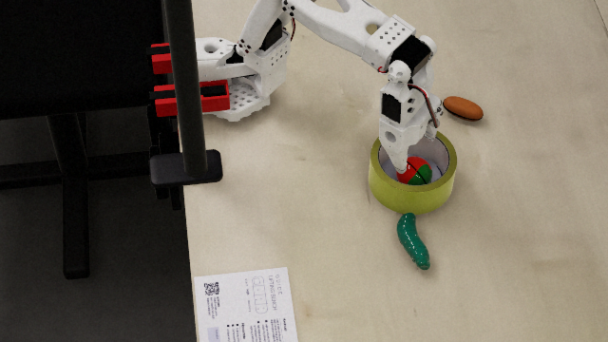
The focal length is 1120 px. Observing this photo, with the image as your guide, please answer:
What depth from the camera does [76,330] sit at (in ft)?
6.630

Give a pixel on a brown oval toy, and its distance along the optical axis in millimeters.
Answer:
(474, 114), 1345 millimeters

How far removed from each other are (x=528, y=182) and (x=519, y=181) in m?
0.011

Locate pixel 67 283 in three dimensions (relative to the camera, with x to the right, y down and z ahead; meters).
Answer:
(-0.439, 0.209, 2.080)

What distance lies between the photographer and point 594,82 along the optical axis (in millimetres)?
1404

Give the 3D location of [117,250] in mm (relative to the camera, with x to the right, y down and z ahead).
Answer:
(-355, 151, 2126)

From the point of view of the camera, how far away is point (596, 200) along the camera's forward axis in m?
1.292

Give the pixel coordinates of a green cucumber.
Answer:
[408,221]

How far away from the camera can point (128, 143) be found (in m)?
2.283

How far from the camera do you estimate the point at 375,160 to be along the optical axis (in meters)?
1.266

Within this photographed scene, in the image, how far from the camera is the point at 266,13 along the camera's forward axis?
3.950 feet

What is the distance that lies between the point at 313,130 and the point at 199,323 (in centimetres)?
29.5

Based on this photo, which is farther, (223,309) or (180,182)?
(180,182)

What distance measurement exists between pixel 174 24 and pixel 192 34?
2.7 centimetres

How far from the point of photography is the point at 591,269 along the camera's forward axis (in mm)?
1235

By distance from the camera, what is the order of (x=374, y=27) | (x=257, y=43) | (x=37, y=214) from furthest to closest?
(x=37, y=214), (x=257, y=43), (x=374, y=27)

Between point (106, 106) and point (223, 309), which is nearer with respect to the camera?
point (223, 309)

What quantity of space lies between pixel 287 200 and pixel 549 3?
0.476 metres

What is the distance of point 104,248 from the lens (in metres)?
2.128
